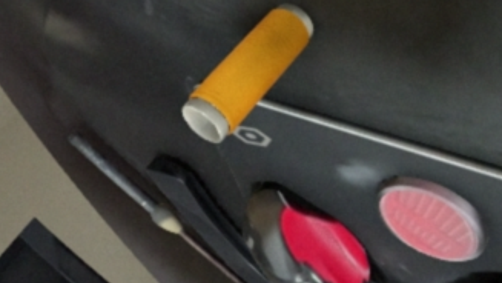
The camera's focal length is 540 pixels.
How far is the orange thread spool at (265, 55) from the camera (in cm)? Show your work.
Physical span: about 5.8 cm
Opposite edges: (194, 130), (305, 14)
Span in pixels = sqrt((305 - 194)^2 + (130 - 14)^2) = 161 px
Distance = focal length * physical span / span in pixels = 540 * 5.8 / 161 = 19.5 cm
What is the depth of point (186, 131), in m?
0.339
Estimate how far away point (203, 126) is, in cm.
18.2
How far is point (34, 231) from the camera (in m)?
0.367
